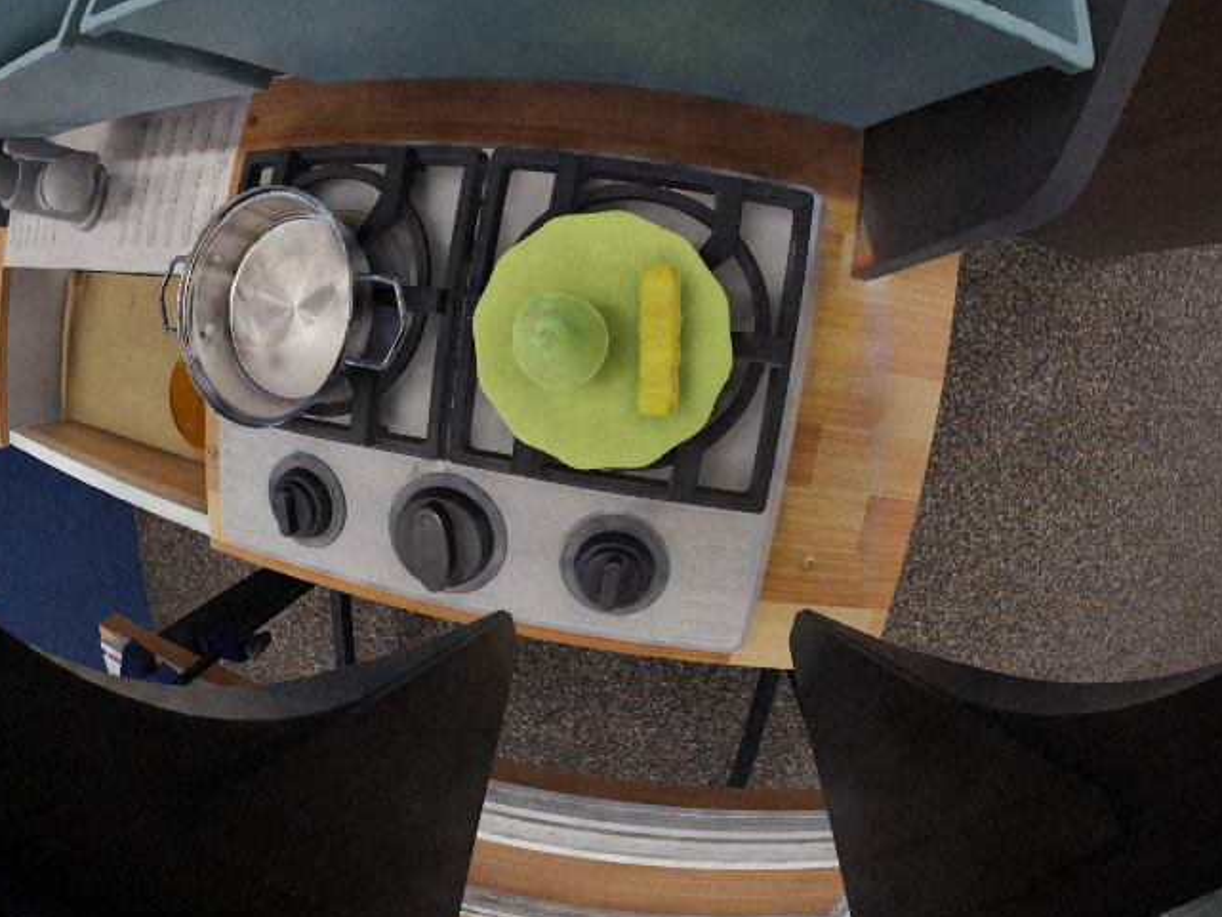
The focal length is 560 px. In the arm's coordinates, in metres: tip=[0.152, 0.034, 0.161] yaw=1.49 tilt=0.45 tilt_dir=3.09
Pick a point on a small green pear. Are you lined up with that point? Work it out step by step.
Small green pear: at (567, 347)
Where the gripper would land: (655, 489)
Gap right in the picture ≈ -0.027 m
Gap up in the picture ≈ 0.059 m
Picture right, in the arm's axes = (cos(yaw), sin(yaw)) = (cos(1.49), sin(1.49)) = (0.081, 0.997)
Picture up, in the arm's axes = (-sin(yaw), cos(yaw)) = (-0.997, 0.081)
Move = gap right × picture right + gap up × picture up = -0.027 × (0.081, 0.997) + 0.059 × (-0.997, 0.081) = (-0.061, -0.022) m
Goal = tip + move = (0.152, 0.034) + (-0.061, -0.022) = (0.091, 0.012) m
Length of the move = √((-0.061)² + (-0.022)²) = 0.065 m
Lined up (within 0.02 m)? 0.065 ≥ 0.02, so no
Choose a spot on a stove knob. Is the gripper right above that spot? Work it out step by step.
Stove knob: at (456, 555)
Where the gripper would land: (655, 489)
Gap right in the picture ≈ -0.087 m
Gap up in the picture ≈ -0.031 m
Picture right, in the arm's axes = (cos(yaw), sin(yaw)) = (cos(1.49), sin(1.49)) = (0.081, 0.997)
Picture up, in the arm's axes = (-sin(yaw), cos(yaw)) = (-0.997, 0.081)
Move = gap right × picture right + gap up × picture up = -0.087 × (0.081, 0.997) + (-0.031) × (-0.997, 0.081) = (0.024, -0.089) m
Goal = tip + move = (0.152, 0.034) + (0.024, -0.089) = (0.176, -0.055) m
Length of the move = √(0.024² + (-0.089)²) = 0.092 m
Lined up (within 0.02 m)? 0.092 ≥ 0.02, so no
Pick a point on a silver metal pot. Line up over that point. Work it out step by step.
Silver metal pot: at (294, 279)
Where the gripper would land: (655, 489)
Gap right in the picture ≈ -0.158 m
Gap up in the picture ≈ 0.092 m
Picture right, in the arm's axes = (cos(yaw), sin(yaw)) = (cos(1.49), sin(1.49)) = (0.081, 0.997)
Picture up, in the arm's axes = (-sin(yaw), cos(yaw)) = (-0.997, 0.081)
Move = gap right × picture right + gap up × picture up = -0.158 × (0.081, 0.997) + 0.092 × (-0.997, 0.081) = (-0.105, -0.150) m
Goal = tip + move = (0.152, 0.034) + (-0.105, -0.150) = (0.047, -0.116) m
Length of the move = √((-0.105)² + (-0.150)²) = 0.183 m
Lined up already (within 0.02 m)? 0.183 ≥ 0.02, so no
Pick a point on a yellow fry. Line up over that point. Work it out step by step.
Yellow fry: at (654, 326)
Where the gripper would land: (655, 489)
Gap right in the picture ≈ 0.000 m
Gap up in the picture ≈ 0.066 m
Picture right, in the arm's axes = (cos(yaw), sin(yaw)) = (cos(1.49), sin(1.49)) = (0.081, 0.997)
Picture up, in the arm's axes = (-sin(yaw), cos(yaw)) = (-0.997, 0.081)
Move = gap right × picture right + gap up × picture up = 0.000 × (0.081, 0.997) + 0.066 × (-0.997, 0.081) = (-0.066, 0.005) m
Goal = tip + move = (0.152, 0.034) + (-0.066, 0.005) = (0.086, 0.039) m
Length of the move = √((-0.066)² + 0.005²) = 0.066 m
Lined up already (within 0.02 m)? 0.066 ≥ 0.02, so no
